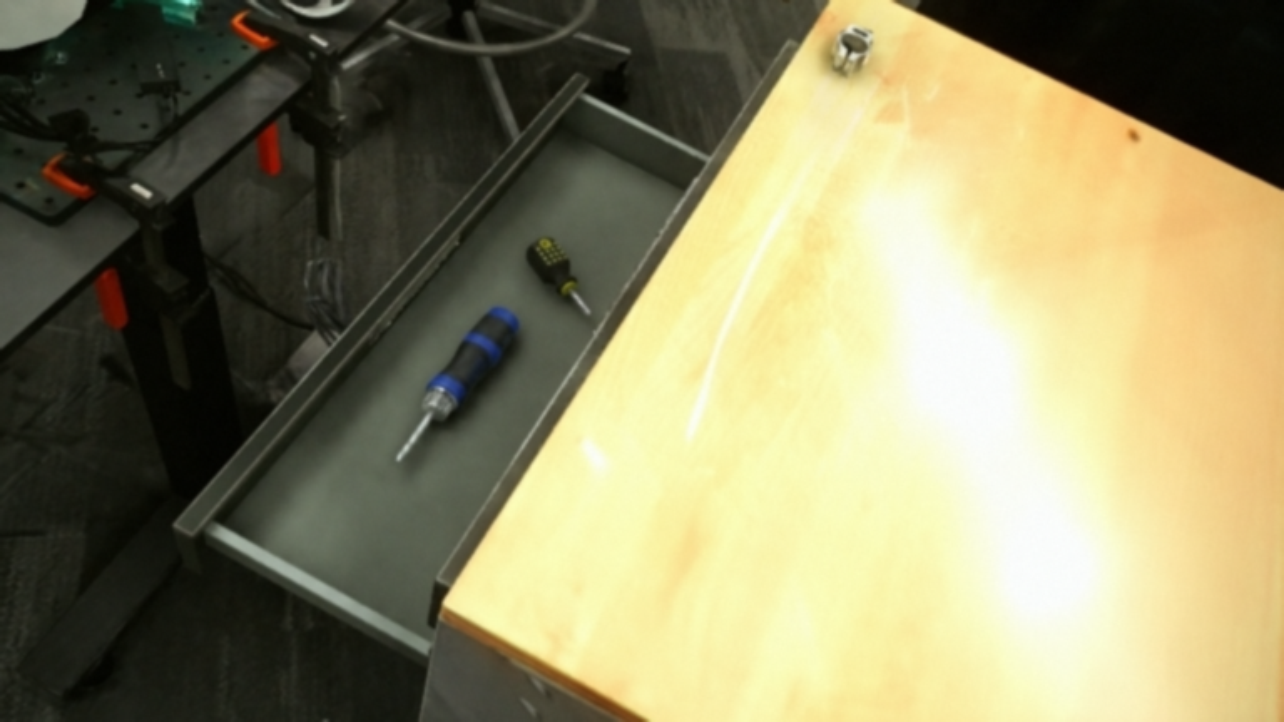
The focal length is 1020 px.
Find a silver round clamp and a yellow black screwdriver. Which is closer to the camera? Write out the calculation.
Silver round clamp: at (855, 44), depth: about 87.7 cm
Yellow black screwdriver: at (554, 271), depth: about 99.7 cm
Comparison: 87.7 < 99.7
Answer: silver round clamp
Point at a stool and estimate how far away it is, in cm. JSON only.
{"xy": [465, 12], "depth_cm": 190.6}
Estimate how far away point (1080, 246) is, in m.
0.803
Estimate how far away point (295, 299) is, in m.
1.655
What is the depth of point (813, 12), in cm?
248.9
